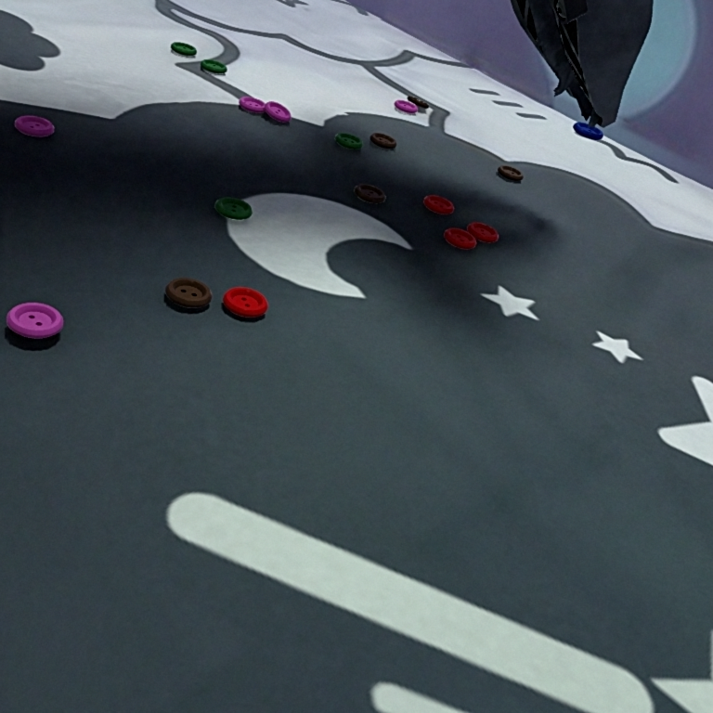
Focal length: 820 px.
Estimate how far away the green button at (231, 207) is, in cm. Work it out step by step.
Physical size ≈ 1.1 cm
Edges: (215, 202), (252, 214)
Size in the image = √((252 - 215)² + (214 - 202)²) = 39 px
Distance from the camera = focal length · physical size / size in the image = 820 · 1.1 / 39 = 23.1 cm
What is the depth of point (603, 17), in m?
0.239
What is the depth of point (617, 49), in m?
0.253
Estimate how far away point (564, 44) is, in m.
0.258
